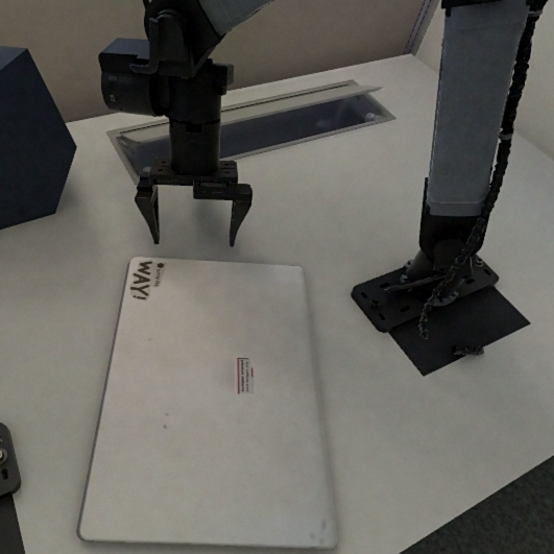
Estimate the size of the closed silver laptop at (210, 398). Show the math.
Physical span ≈ 31.5 cm
Edge pixels: (206, 545), (215, 260)
Apparent span = √((215 - 206)² + (545 - 260)²) = 285 px
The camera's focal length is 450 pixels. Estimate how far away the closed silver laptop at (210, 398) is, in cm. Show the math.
Distance = focal length · physical span / apparent span = 450 · 31.5 / 285 = 49.7 cm
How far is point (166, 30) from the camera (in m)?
0.397
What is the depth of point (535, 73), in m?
0.773
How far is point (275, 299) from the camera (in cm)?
54.6
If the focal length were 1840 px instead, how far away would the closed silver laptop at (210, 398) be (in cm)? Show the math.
Distance = focal length · physical span / apparent span = 1840 · 31.5 / 285 = 203.4 cm
